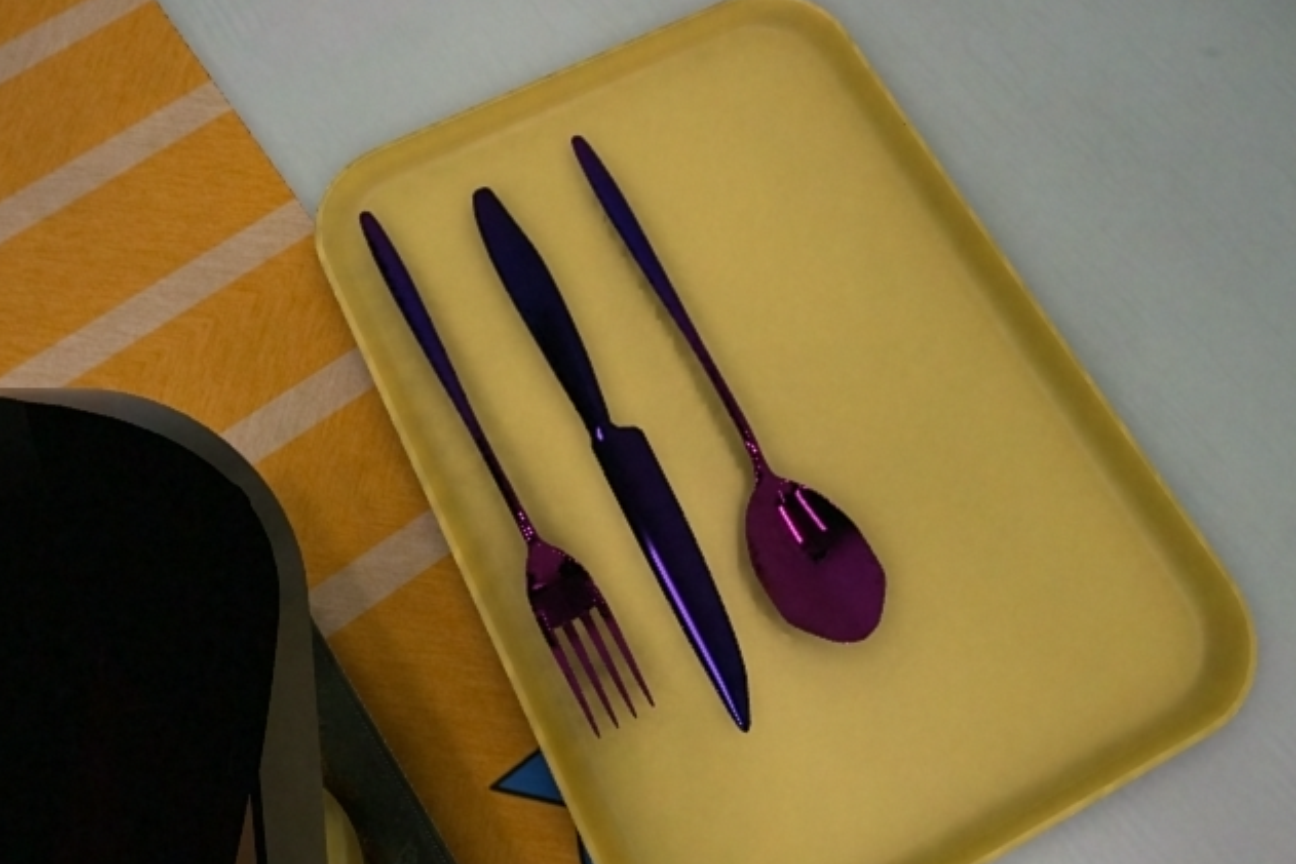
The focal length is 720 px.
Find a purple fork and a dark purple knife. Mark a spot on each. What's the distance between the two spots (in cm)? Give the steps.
Purple fork: at (574, 598), depth ~ 24.0 cm
Dark purple knife: at (672, 546), depth ~ 24.4 cm
Gap in the image plane ~ 3.7 cm
Depth gap = 24.4 - 24.0 = 0.4 cm
Total distance = sqrt(gap in the image plane**2 + depth gap**2) = sqrt(3.7**2 + 0.4**2) = 3.7 cm
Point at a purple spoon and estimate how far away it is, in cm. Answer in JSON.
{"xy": [826, 557], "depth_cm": 24.1}
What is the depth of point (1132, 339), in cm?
26.6
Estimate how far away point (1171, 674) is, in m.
0.235
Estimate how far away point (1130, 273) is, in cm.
27.2
